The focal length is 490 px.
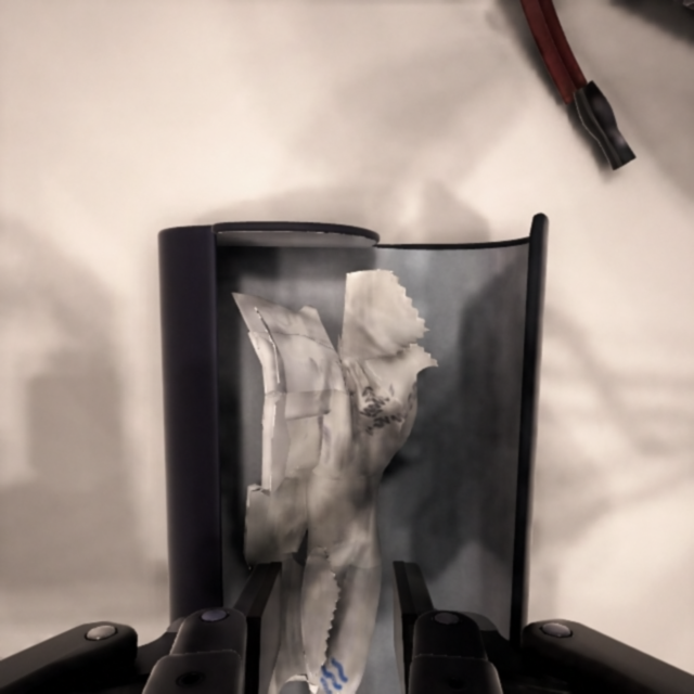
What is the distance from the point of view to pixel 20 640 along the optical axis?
14.6 centimetres

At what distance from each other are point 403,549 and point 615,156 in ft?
0.418

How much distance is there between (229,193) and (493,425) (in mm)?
97

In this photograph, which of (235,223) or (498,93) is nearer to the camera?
(235,223)

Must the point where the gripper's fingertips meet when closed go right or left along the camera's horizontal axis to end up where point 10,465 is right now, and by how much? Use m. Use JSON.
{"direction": "left", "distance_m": 0.094}

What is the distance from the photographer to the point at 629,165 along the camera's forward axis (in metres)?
0.143

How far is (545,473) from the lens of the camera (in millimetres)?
151

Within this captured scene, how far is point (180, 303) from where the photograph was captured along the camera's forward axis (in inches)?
4.48

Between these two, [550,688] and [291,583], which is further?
[291,583]

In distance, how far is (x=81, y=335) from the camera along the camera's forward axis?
0.451 feet

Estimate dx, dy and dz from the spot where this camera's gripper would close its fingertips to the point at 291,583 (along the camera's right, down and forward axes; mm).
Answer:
(-14, -1, 8)

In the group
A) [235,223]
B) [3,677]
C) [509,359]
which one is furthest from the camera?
[509,359]

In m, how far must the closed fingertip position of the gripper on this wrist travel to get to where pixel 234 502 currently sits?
0.040

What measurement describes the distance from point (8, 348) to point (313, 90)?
111 millimetres

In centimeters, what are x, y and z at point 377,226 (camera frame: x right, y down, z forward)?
(0.9, -3.5, 14.0)

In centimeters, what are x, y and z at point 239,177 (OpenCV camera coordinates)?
(-3.0, -4.7, 13.6)

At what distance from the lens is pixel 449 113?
0.451 feet

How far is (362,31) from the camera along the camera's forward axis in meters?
0.134

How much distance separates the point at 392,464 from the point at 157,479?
69 mm

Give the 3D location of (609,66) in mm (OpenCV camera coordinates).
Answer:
(75, -80, 139)

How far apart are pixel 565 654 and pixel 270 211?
11.9 centimetres

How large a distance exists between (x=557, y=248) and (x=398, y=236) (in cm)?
4.8

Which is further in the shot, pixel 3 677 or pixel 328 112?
pixel 328 112

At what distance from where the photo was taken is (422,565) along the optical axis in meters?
0.148

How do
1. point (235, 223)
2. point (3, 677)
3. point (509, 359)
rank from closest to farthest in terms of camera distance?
point (3, 677), point (235, 223), point (509, 359)

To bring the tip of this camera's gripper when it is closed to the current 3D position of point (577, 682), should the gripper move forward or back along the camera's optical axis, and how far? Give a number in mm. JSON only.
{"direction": "back", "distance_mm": 59}

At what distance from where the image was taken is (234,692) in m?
0.061
